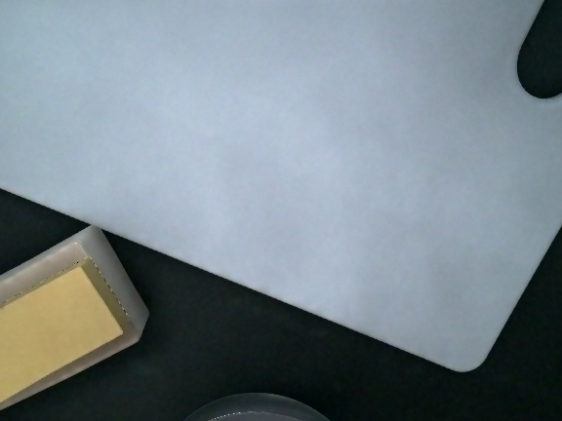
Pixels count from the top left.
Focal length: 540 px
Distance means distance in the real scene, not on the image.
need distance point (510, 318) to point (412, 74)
3.8 inches.

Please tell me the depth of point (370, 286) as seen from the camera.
7.5 inches.

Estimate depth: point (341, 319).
7.6 inches.

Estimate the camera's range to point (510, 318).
8.0 inches.

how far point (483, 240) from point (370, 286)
1.6 inches.

